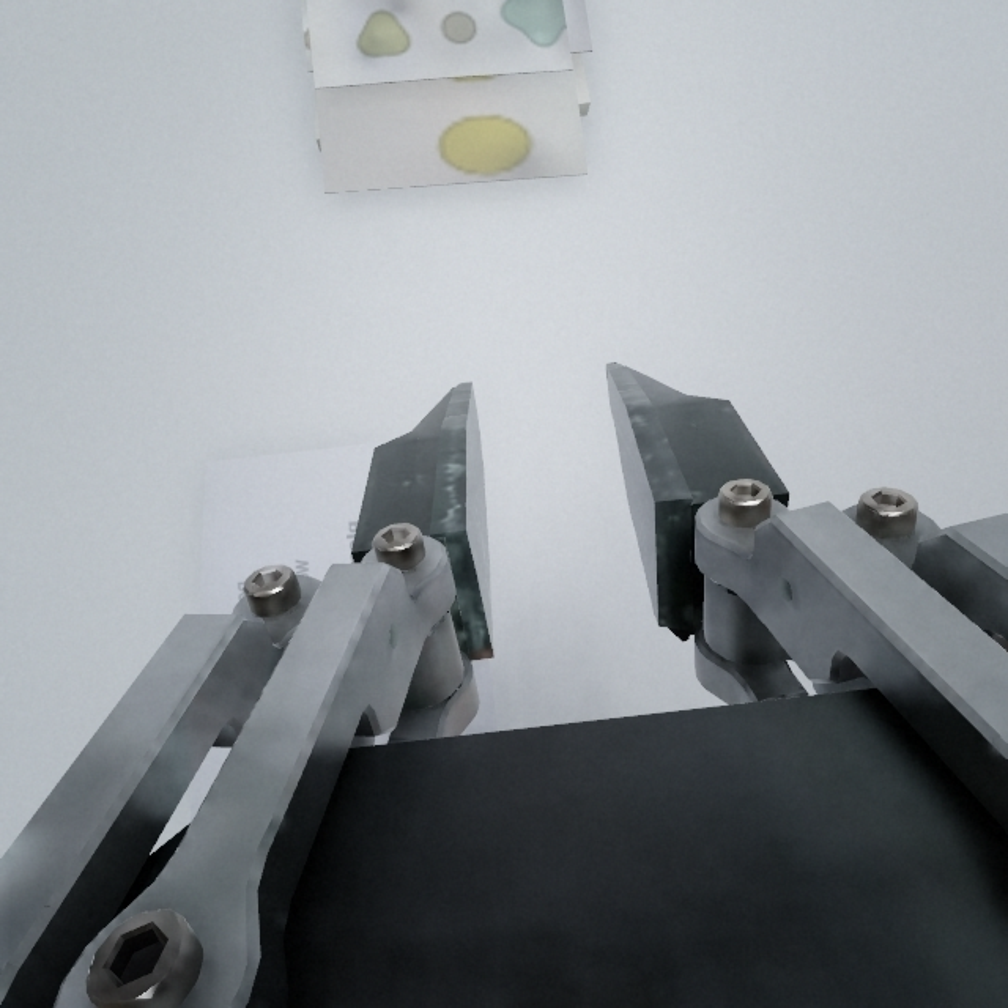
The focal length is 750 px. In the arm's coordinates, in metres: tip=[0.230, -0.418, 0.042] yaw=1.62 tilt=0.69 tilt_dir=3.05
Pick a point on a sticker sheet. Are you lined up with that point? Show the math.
Sticker sheet: at (578, 10)
Spot straight below the gripper: (515, 454)
Gap right in the picture ~ 0.032 m
Gap up in the picture ~ 0.122 m
Picture right, in the arm's axes = (cos(yaw), sin(yaw)) = (cos(1.62), sin(1.62)) = (-0.049, 0.999)
Picture up, in the arm's axes = (-sin(yaw), cos(yaw)) = (-0.999, -0.049)
Move = gap right * picture right + gap up * picture up = 0.032 * (-0.049, 0.999) + 0.122 * (-0.999, -0.049) = (-0.123, 0.026) m
New position = tip + move = (0.230, -0.418) + (-0.123, 0.026) = (0.107, -0.392) m
Length of the move = sqrt((-0.123)**2 + 0.026**2) = 0.126 m
Lined up (within 0.02 m)? 0.126 >= 0.02, so no
